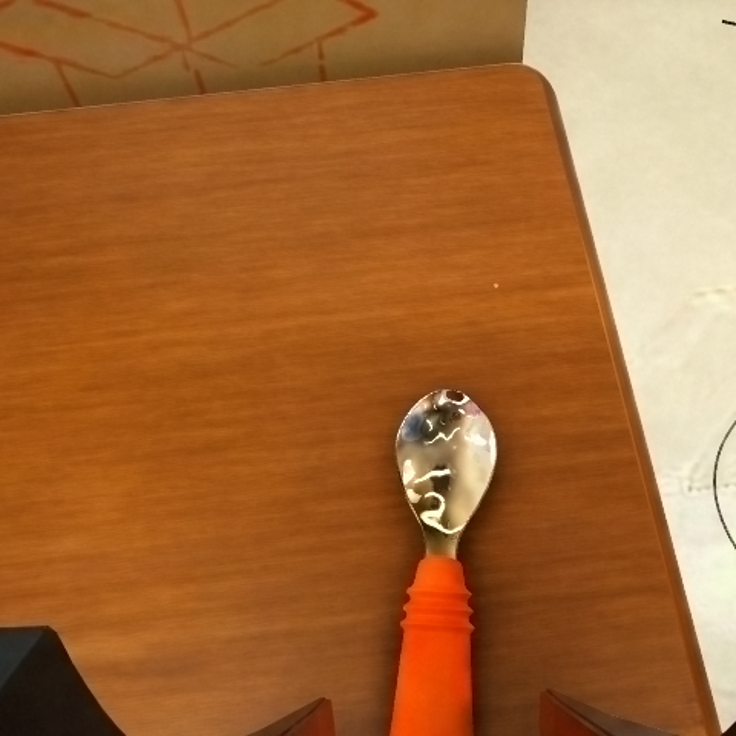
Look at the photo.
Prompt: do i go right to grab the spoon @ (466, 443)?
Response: yes

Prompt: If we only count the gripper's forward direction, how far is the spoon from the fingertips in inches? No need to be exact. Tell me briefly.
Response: 2 in more.

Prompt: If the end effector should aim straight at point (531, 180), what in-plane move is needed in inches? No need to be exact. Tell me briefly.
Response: About 1 in right and 4 in up.

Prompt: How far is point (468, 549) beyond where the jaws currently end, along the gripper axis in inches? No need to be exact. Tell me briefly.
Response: Estimated 2 in.

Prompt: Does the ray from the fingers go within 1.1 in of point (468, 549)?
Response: yes

